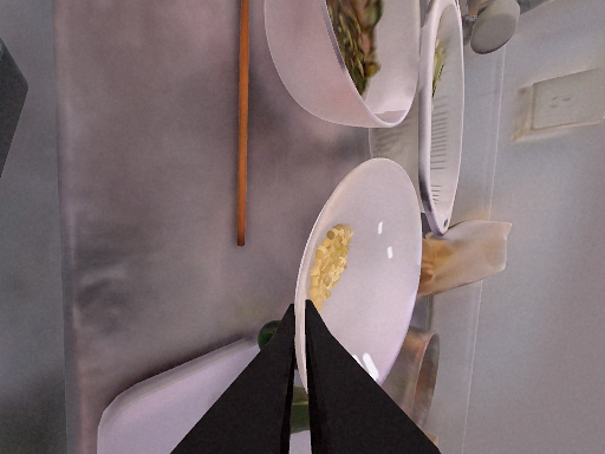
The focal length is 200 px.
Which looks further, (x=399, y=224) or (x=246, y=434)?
(x=399, y=224)

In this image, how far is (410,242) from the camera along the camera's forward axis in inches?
8.44

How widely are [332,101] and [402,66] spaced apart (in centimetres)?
13.8

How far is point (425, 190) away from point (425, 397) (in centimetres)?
46.8

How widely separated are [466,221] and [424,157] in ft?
0.868

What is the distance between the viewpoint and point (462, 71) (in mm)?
327

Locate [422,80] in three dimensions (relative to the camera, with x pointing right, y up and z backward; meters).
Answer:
(0.125, 0.152, -0.208)

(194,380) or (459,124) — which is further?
(459,124)

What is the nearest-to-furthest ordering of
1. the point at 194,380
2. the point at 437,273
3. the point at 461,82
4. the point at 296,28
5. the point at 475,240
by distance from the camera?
the point at 296,28 → the point at 194,380 → the point at 461,82 → the point at 475,240 → the point at 437,273

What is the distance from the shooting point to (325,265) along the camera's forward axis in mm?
159

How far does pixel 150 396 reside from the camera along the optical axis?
0.130 meters

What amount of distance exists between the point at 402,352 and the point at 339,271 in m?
0.297

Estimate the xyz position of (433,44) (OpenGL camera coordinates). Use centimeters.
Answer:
(13.4, 18.7, -20.4)

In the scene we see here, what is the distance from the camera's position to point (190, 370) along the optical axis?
0.487 feet

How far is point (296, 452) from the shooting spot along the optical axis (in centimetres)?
24.1

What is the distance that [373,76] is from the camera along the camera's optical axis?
23.6 centimetres

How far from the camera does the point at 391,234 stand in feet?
0.690
